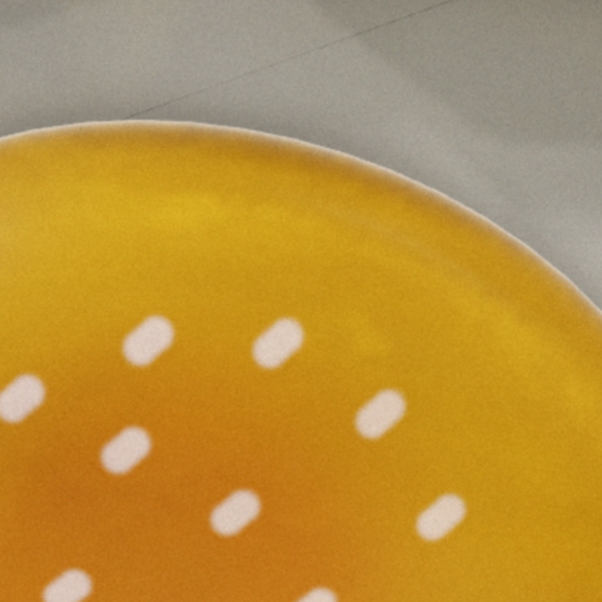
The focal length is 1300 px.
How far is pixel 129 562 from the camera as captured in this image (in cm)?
7.5

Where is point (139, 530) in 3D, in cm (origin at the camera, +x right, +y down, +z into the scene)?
(-0.9, 1.3, 7.5)

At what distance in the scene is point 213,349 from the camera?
0.243 ft

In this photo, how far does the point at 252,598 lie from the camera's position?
76mm

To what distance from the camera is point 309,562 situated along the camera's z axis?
0.076m

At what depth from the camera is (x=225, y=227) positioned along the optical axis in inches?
2.94

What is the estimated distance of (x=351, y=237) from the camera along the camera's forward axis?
0.249 feet

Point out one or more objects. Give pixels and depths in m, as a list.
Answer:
- toy bun [386,552]: 0.076 m

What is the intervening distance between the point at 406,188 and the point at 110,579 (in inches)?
1.16

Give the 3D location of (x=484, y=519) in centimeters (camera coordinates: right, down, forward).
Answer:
(1.1, 1.3, 7.7)

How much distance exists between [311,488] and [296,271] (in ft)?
0.042

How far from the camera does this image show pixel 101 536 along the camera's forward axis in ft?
0.246

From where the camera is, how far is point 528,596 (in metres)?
0.078

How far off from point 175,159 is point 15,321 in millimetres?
13
